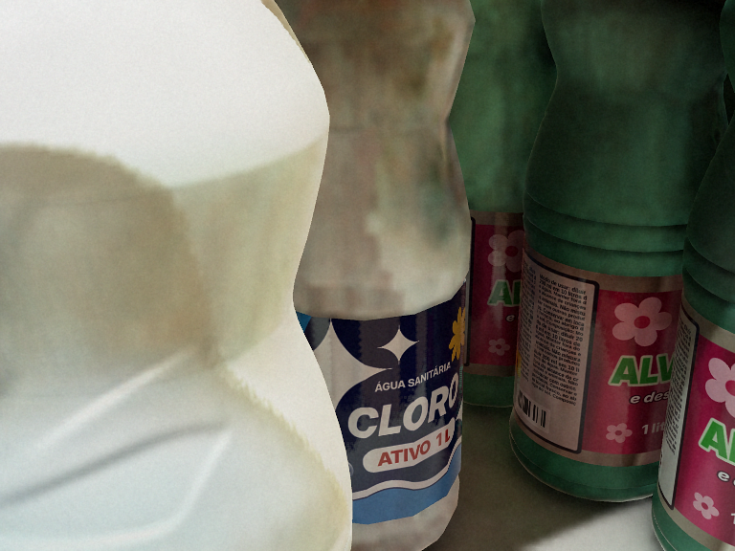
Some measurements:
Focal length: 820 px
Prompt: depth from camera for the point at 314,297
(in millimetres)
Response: 263 millimetres

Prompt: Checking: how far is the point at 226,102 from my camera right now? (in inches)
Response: 4.1 inches

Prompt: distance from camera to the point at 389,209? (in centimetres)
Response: 25.3 centimetres

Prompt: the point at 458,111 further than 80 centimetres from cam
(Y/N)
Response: N

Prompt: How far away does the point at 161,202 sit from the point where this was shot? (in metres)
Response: 0.099 metres

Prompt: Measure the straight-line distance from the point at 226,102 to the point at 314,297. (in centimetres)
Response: 16.2 centimetres

